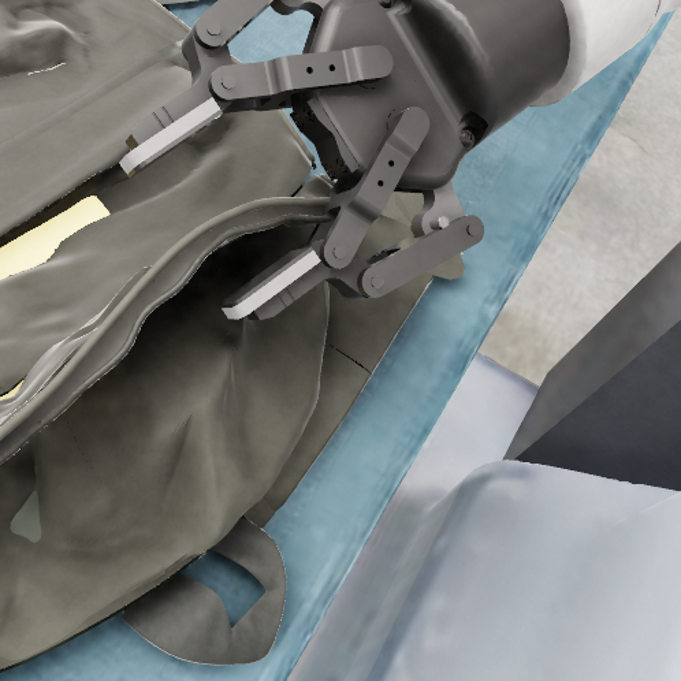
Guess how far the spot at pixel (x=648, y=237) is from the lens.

~1.526 metres

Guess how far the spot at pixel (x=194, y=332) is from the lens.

~0.347 metres

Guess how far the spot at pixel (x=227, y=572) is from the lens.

~0.362 metres

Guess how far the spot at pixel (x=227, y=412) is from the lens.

~0.330 metres

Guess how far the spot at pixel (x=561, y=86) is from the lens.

~0.347 metres

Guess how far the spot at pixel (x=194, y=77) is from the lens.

~0.298 metres

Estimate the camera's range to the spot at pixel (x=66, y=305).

~0.345 metres

